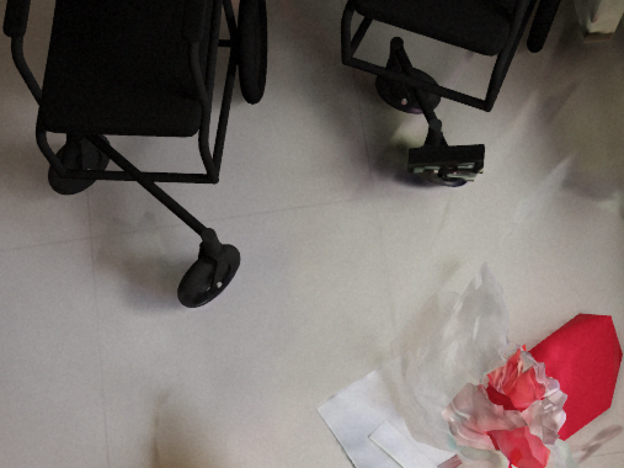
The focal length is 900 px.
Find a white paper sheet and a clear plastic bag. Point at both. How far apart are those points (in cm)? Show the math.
White paper sheet: pixel (366, 393), depth ≈ 238.1 cm
Clear plastic bag: pixel (491, 418), depth ≈ 224.0 cm
Difference across the image ≈ 31.0 cm
Depth difference = 238.1 − 224.0 = 14.1 cm
Straight-line distance = √(difference across the image² + depth difference²) = √(31.0² + 14.1²) = 34.1 cm
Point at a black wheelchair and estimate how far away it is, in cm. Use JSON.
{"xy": [133, 46], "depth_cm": 207.8}
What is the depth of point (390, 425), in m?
2.35
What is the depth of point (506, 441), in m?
2.26
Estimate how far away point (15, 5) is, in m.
1.92
